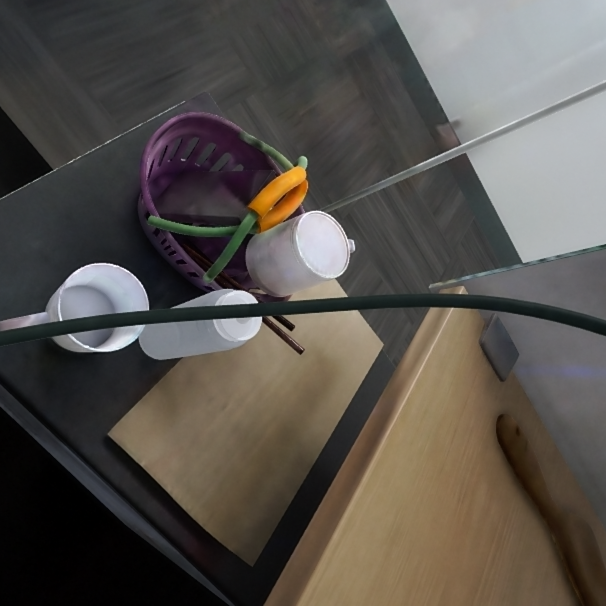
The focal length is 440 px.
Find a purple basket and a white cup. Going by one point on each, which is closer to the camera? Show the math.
Purple basket: at (231, 143), depth ≈ 47.3 cm
White cup: at (317, 255), depth ≈ 40.8 cm
Compare the depths: 40.8 < 47.3
Closer to the camera: white cup
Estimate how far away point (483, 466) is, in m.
0.413
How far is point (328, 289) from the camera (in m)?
0.633
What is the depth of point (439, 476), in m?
0.370
